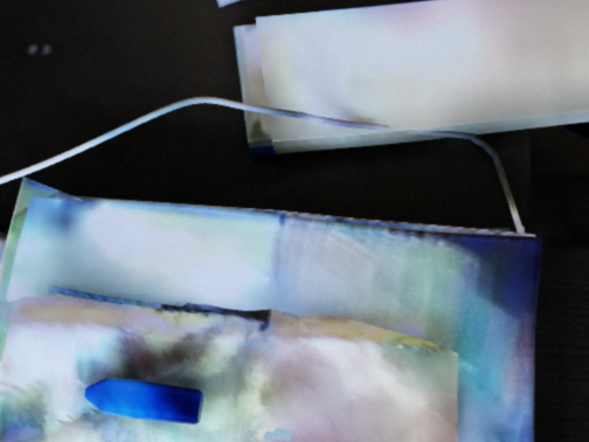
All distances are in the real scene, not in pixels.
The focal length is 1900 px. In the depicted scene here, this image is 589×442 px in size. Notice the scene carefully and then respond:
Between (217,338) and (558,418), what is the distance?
0.835 meters

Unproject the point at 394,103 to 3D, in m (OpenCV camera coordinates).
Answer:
(0.061, -0.071, 1.156)

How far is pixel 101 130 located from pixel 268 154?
10.6cm

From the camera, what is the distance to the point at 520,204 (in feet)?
3.779

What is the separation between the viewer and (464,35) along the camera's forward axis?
1.168m

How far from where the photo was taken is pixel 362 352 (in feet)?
3.463

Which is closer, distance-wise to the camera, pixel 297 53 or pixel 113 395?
pixel 113 395

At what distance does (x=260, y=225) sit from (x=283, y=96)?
0.321ft

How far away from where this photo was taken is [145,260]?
3.612 ft

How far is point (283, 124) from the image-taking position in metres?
1.155

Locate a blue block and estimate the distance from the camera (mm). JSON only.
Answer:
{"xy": [130, 394], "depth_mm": 1047}

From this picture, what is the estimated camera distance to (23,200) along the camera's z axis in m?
1.120

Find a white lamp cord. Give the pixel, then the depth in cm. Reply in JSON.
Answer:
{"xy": [87, 145], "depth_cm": 110.7}

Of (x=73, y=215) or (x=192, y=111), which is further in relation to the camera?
(x=192, y=111)

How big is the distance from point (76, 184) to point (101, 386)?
170 millimetres

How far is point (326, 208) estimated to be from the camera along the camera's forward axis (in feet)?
3.802

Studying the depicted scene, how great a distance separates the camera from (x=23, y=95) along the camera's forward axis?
3.924ft

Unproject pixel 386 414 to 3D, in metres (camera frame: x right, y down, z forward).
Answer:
(0.051, 0.107, 1.052)
